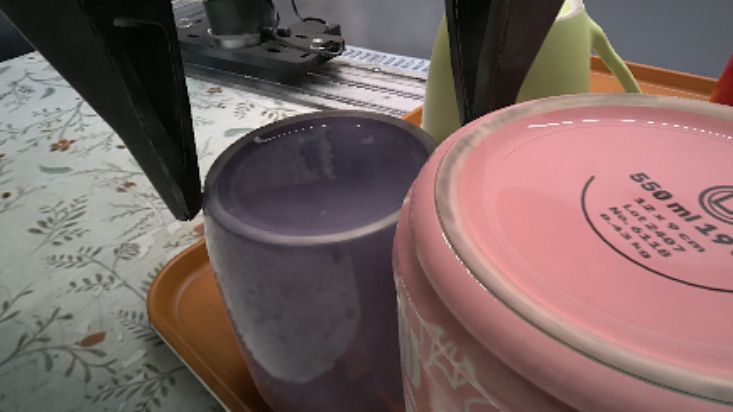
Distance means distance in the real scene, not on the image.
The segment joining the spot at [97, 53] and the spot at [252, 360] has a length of 10.0 cm.
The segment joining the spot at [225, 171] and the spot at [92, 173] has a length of 23.7 cm.
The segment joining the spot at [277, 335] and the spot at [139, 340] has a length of 11.4 cm.
